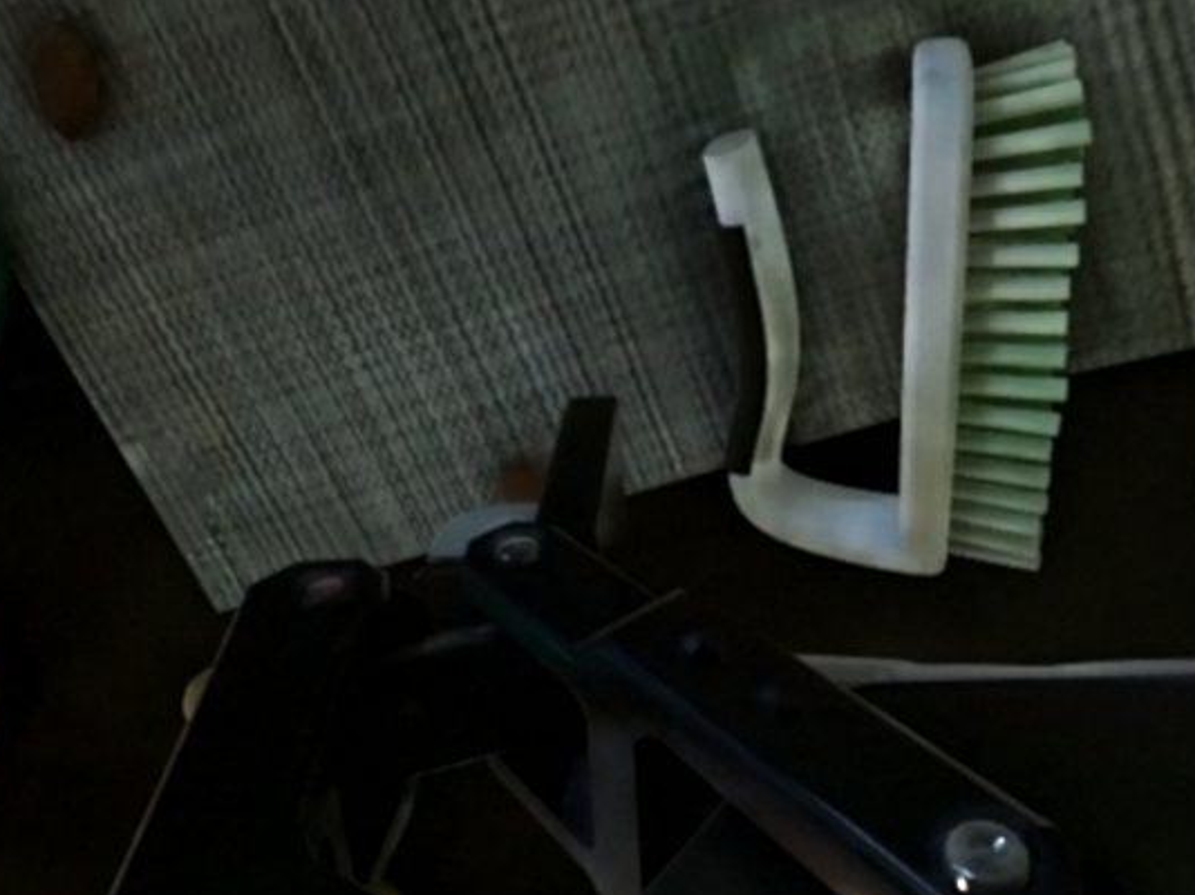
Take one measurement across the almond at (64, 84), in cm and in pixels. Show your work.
Physical size ≈ 2.0 cm
Edges: (46, 31), (82, 138)
Apparent size = sqrt((82 - 46)^2 + (138 - 31)^2) = 113 px
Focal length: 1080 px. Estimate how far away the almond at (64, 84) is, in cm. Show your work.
Depth = focal length * physical size / apparent size = 1080 * 2.0 / 113 = 19.1 cm
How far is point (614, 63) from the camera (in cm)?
20.4
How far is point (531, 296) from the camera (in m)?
0.222
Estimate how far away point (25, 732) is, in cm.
26.9
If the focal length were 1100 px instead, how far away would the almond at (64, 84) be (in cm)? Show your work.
Depth = focal length * physical size / apparent size = 1100 * 2.0 / 113 = 19.5 cm
